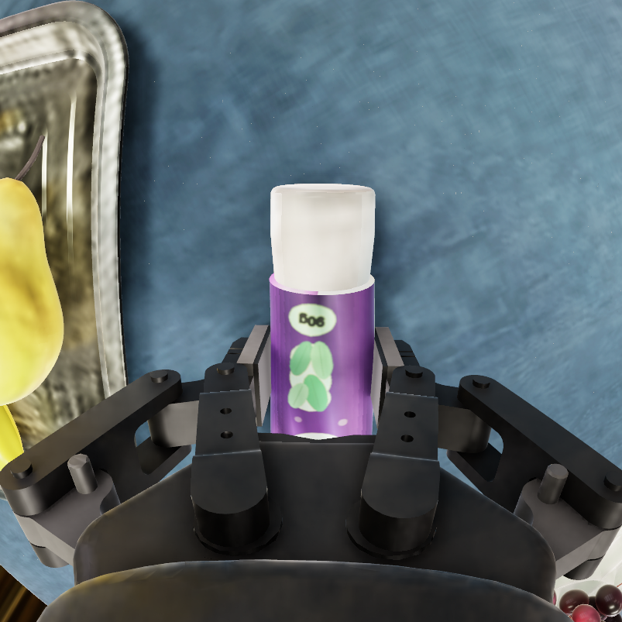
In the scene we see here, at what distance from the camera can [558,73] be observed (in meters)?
0.134

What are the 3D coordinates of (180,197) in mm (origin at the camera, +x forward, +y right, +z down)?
(157, -51, -45)

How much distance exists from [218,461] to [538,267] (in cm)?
15.2

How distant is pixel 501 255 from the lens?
0.159 metres

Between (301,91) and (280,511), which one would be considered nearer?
(280,511)

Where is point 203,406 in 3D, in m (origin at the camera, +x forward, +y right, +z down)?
(0.088, -0.023, 0.020)

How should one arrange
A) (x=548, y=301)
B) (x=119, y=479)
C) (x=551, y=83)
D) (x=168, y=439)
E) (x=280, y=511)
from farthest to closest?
(x=548, y=301), (x=551, y=83), (x=168, y=439), (x=119, y=479), (x=280, y=511)

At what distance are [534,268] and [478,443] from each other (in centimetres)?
9.0

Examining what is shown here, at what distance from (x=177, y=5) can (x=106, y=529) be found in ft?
0.574

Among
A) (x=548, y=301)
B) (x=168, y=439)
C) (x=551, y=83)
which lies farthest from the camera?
(x=548, y=301)

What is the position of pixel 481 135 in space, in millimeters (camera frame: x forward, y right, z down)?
(145, 65, -69)

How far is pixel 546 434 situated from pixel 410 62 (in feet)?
0.441

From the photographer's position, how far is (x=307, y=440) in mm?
88

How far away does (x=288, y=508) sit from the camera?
2.62 inches

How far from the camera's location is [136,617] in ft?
0.076

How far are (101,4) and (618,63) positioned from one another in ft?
0.722

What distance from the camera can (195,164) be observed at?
0.153m

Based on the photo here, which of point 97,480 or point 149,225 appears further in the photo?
point 149,225

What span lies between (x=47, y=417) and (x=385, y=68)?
0.747 feet

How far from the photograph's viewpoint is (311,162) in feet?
0.497

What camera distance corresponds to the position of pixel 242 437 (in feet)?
0.253

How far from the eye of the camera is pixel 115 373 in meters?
0.161

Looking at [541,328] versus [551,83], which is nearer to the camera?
[551,83]
